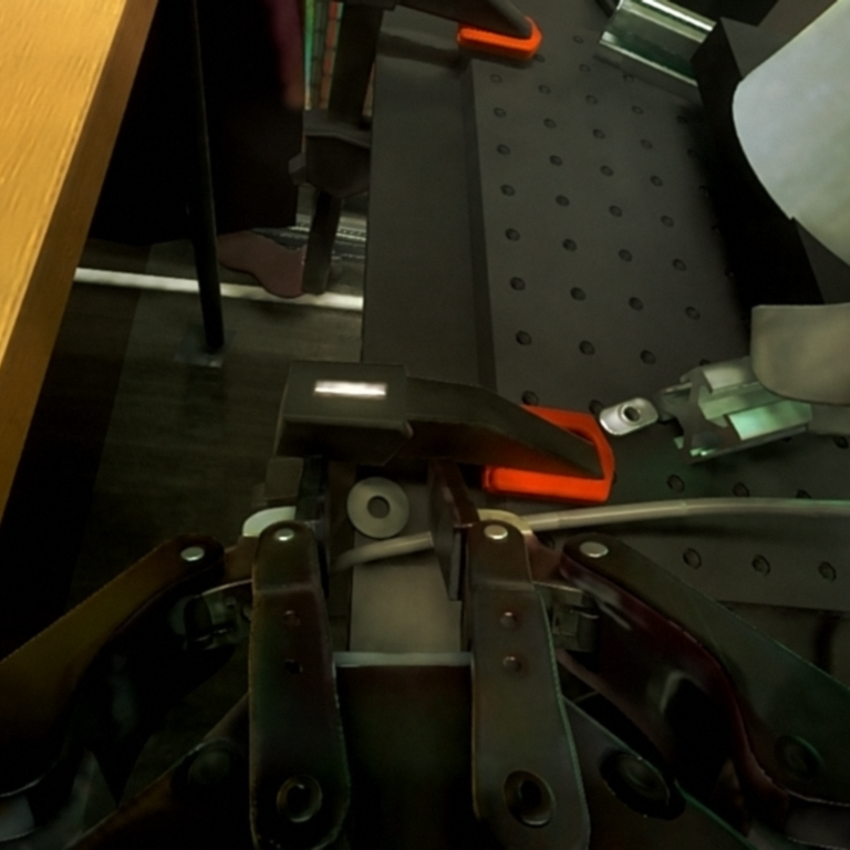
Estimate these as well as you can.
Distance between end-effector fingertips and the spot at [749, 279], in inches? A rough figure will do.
Around 8 in, I'd say.
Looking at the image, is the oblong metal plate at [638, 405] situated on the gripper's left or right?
Right, that's it.
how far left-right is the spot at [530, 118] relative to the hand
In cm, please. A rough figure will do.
From here, 8 cm right.
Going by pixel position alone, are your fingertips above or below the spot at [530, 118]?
In the camera image, the fingertips are below the spot at [530, 118].
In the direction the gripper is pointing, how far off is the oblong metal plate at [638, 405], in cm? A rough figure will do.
Still 4 cm.
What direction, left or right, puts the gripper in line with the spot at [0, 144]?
Hmm, left.
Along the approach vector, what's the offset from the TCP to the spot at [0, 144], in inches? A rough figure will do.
About 3 in.
